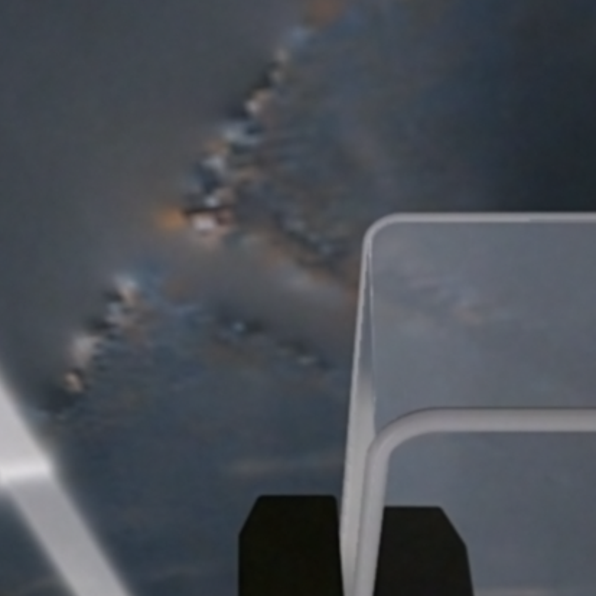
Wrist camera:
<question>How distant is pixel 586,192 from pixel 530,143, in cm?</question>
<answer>1 cm</answer>
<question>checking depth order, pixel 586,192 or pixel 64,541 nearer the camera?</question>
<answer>Pixel 586,192</answer>
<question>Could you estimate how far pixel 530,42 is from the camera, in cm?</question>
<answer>13 cm</answer>
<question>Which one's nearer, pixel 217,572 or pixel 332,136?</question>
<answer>Pixel 332,136</answer>
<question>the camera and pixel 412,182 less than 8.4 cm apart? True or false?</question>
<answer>False</answer>
